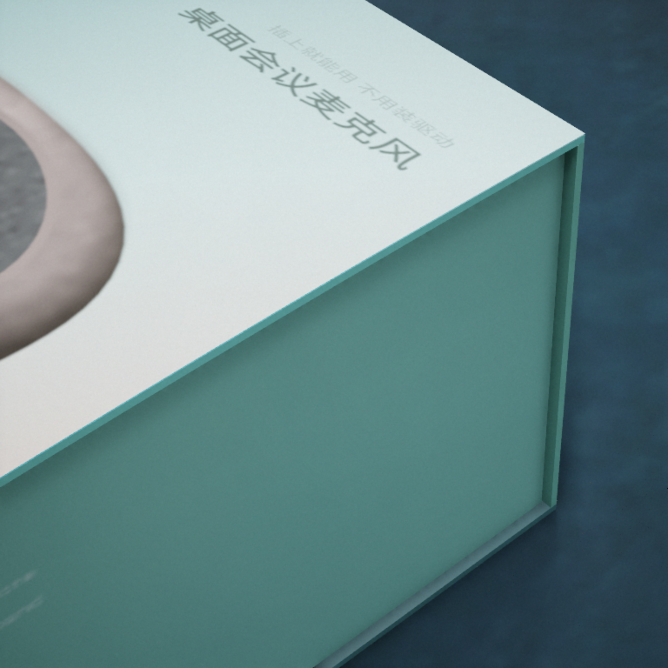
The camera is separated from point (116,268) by 0.231 meters.
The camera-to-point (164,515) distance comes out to 0.234 meters.
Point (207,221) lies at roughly 0.238 meters from the camera.
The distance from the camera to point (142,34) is 0.279 meters.
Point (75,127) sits 0.258 meters from the camera.
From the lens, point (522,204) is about 0.253 meters away.
